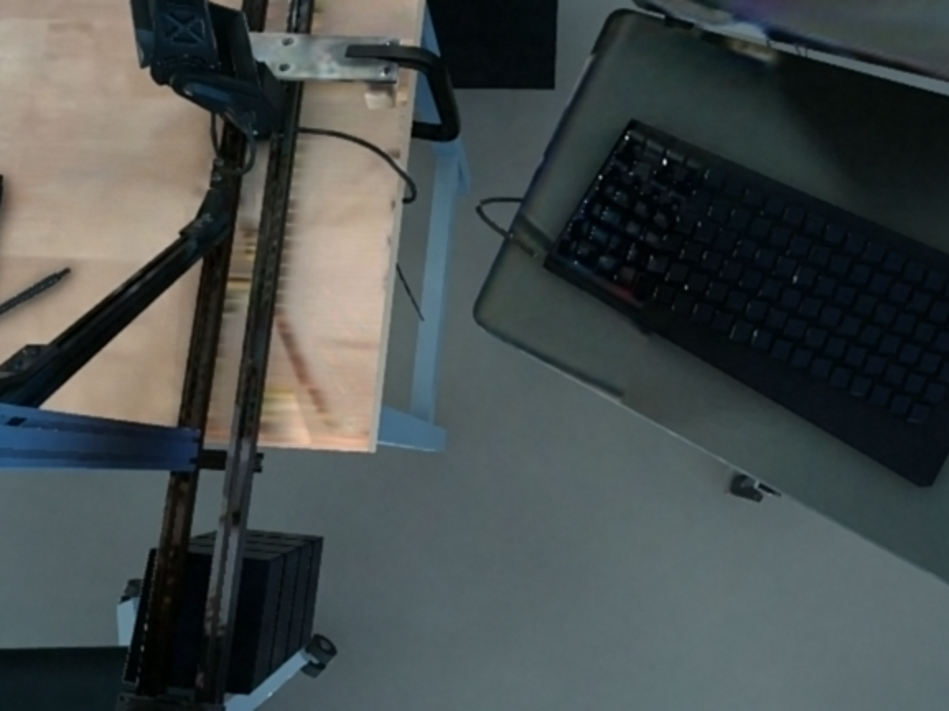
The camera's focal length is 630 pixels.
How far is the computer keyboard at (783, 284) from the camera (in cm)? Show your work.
Actual span ≈ 17.9 cm
Opposite edges: (734, 379), (826, 202)
Apparent span = sqrt((826 - 734)^2 + (379 - 202)^2) = 199 px
Depth = focal length * actual span / apparent span = 630 * 17.9 / 199 = 56.7 cm
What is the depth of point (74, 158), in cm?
68.1
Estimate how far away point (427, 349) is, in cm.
127.3
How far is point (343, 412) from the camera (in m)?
0.623
